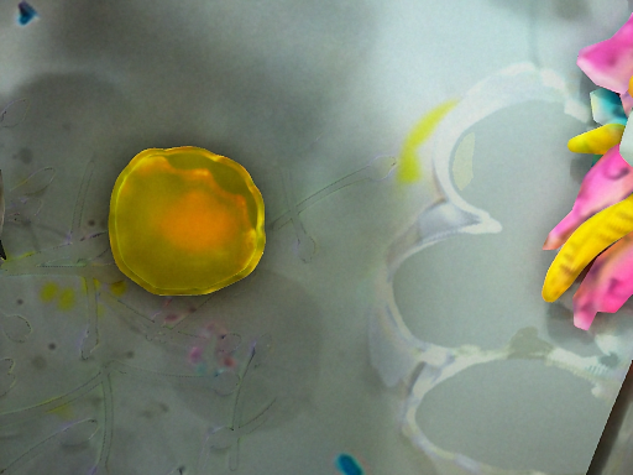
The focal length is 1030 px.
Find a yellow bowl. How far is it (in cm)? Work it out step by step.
Pixel: (168, 241)
Edges: (108, 224), (264, 217)
Size in the image = √((264 - 108)² + (224 - 217)²) = 156 px
Actual size ≈ 5.8 cm
Depth = focal length × actual size / size in the image = 1030 × 5.8 / 156 = 38.3 cm
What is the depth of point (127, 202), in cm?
39.1
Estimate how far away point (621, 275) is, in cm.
40.7
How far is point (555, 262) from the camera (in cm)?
40.2
